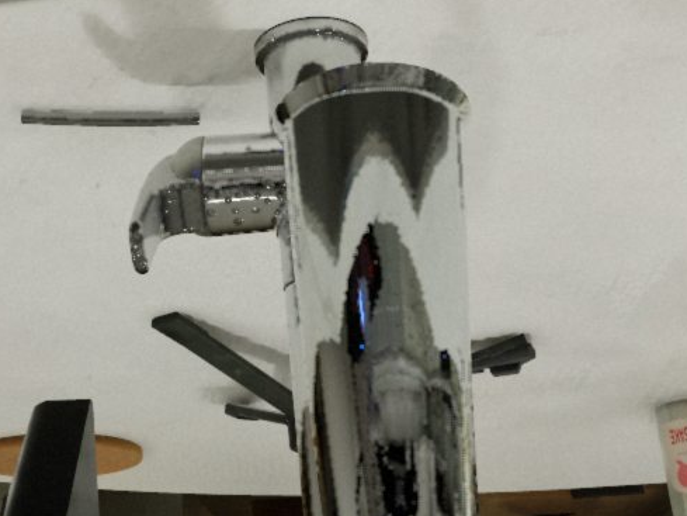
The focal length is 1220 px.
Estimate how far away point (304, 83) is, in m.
0.287
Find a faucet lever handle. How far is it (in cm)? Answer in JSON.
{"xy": [183, 189], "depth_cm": 50.1}
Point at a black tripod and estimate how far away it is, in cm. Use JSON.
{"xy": [262, 388], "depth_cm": 94.7}
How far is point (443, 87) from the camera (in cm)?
28.5
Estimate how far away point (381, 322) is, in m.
0.255
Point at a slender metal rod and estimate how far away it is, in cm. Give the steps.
Pixel: (100, 118)
Opposite edges: (21, 118), (200, 120)
Span in pixels = √((200 − 21)² + (120 − 118)²) = 179 px
Real span ≈ 8.6 cm
Distance from the camera = focal length × real span / span in pixels = 1220 × 8.6 / 179 = 58.6 cm
